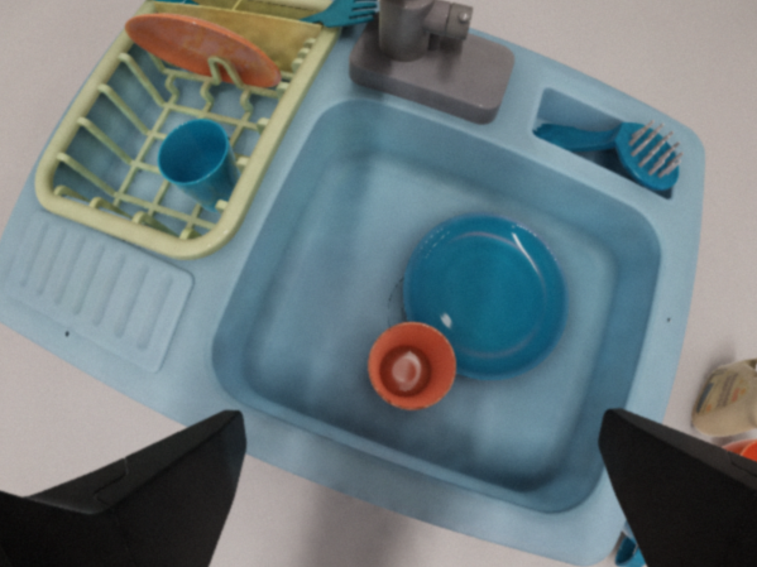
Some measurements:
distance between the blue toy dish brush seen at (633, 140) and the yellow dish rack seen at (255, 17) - 23 centimetres
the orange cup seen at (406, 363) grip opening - 4 centimetres
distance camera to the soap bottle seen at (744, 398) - 24 centimetres
